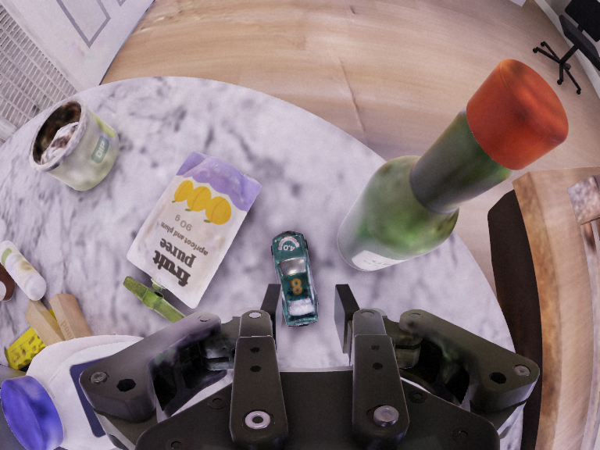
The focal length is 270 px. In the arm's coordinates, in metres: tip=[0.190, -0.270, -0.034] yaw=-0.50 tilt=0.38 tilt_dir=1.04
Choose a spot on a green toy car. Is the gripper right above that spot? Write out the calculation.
Green toy car: at (288, 253)
Where the gripper would land: (305, 298)
Error right in the picture ≈ -0.012 m
Error up in the picture ≈ 0.032 m
Picture right, in the arm's axes = (cos(yaw), sin(yaw)) = (cos(-0.50), sin(-0.50)) = (0.878, -0.479)
Picture up, in the arm's axes = (-sin(yaw), cos(yaw)) = (0.479, 0.878)
Move = error right × picture right + error up × picture up = -0.012 × (0.878, -0.479) + 0.032 × (0.479, 0.878) = (0.005, 0.034) m
New position = tip + move = (0.190, -0.270) + (0.005, 0.034) = (0.195, -0.236) m
Distance to move = √(0.005² + 0.034²) = 0.034 m
Lined up (within 0.02 m)? 0.034 ≥ 0.02, so no
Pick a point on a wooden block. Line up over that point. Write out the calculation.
Wooden block: at (67, 308)
Where the gripper would land: (305, 298)
Error right in the picture ≈ -0.214 m
Error up in the picture ≈ -0.027 m
Picture right, in the arm's axes = (cos(yaw), sin(yaw)) = (cos(-0.50), sin(-0.50)) = (0.878, -0.479)
Picture up, in the arm's axes = (-sin(yaw), cos(yaw)) = (0.479, 0.878)
Move = error right × picture right + error up × picture up = -0.214 × (0.878, -0.479) + (-0.027) × (0.479, 0.878) = (-0.201, 0.079) m
New position = tip + move = (0.190, -0.270) + (-0.201, 0.079) = (-0.011, -0.191) m
Distance to move = √((-0.201)² + 0.079²) = 0.216 m
Lined up before the move (within 0.02 m)? 0.216 ≥ 0.02, so no
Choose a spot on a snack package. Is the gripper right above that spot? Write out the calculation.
Snack package: at (205, 210)
Where the gripper would land: (305, 298)
Error right in the picture ≈ -0.073 m
Error up in the picture ≈ 0.060 m
Picture right, in the arm's axes = (cos(yaw), sin(yaw)) = (cos(-0.50), sin(-0.50)) = (0.878, -0.479)
Picture up, in the arm's axes = (-sin(yaw), cos(yaw)) = (0.479, 0.878)
Move = error right × picture right + error up × picture up = -0.073 × (0.878, -0.479) + 0.060 × (0.479, 0.878) = (-0.035, 0.088) m
New position = tip + move = (0.190, -0.270) + (-0.035, 0.088) = (0.155, -0.182) m
Distance to move = √((-0.035)² + 0.088²) = 0.095 m
Lined up (within 0.02 m)? 0.095 ≥ 0.02, so no
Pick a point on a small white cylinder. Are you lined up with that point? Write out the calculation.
Small white cylinder: at (8, 262)
Where the gripper would land: (305, 298)
Error right in the picture ≈ -0.320 m
Error up in the picture ≈ 0.008 m
Picture right, in the arm's axes = (cos(yaw), sin(yaw)) = (cos(-0.50), sin(-0.50)) = (0.878, -0.479)
Picture up, in the arm's axes = (-sin(yaw), cos(yaw)) = (0.479, 0.878)
Move = error right × picture right + error up × picture up = -0.320 × (0.878, -0.479) + 0.008 × (0.479, 0.878) = (-0.277, 0.160) m
New position = tip + move = (0.190, -0.270) + (-0.277, 0.160) = (-0.087, -0.110) m
Distance to move = √((-0.277)² + 0.160²) = 0.320 m
Lined up (within 0.02 m)? 0.320 ≥ 0.02, so no
